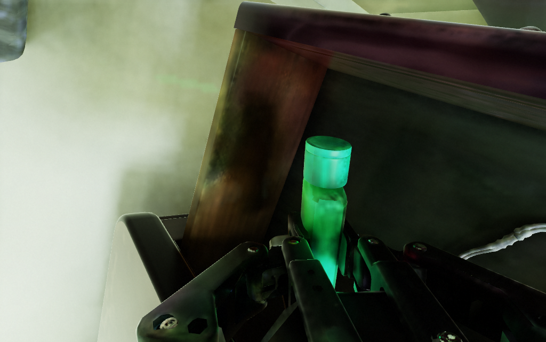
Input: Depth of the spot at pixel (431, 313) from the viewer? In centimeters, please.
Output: about 7.5 cm
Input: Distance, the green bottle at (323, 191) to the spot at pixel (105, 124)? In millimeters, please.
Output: about 210 mm
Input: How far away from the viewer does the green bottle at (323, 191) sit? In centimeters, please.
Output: about 13.3 cm
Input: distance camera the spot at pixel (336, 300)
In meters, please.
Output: about 0.080 m
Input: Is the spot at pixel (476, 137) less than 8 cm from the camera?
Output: no
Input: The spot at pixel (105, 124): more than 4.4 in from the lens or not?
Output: yes
